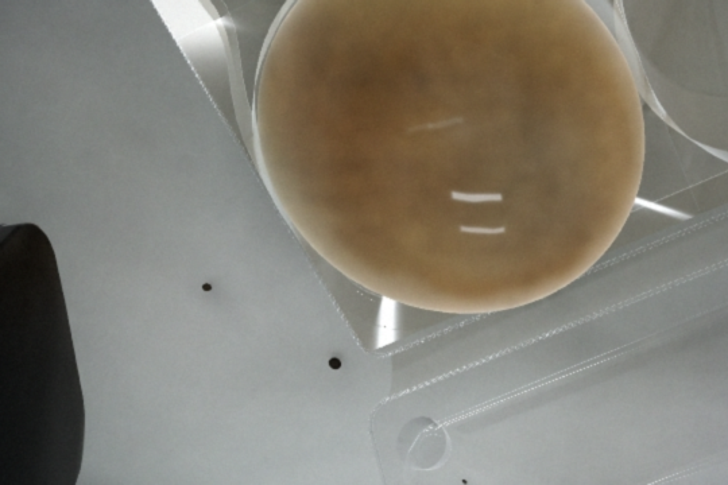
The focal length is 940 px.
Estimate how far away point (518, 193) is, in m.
0.090
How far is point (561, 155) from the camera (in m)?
0.090
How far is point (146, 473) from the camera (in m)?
0.191
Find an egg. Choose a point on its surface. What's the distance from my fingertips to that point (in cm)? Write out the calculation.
Where the fingertips would meet: pixel (427, 304), depth ≈ 7.5 cm
Egg: pixel (352, 117), depth ≈ 9.5 cm
Ahead = object depth - fingertip depth = 9.5 - 7.5 = 2.0 cm
Right of the fingertips ≈ -0.8 cm
Down from the fingertips ≈ -1.8 cm
Straight-line distance = √(ahead² + right² + down²) = √(2.0² + (-0.8)² + (-1.8)²) = 2.8 cm
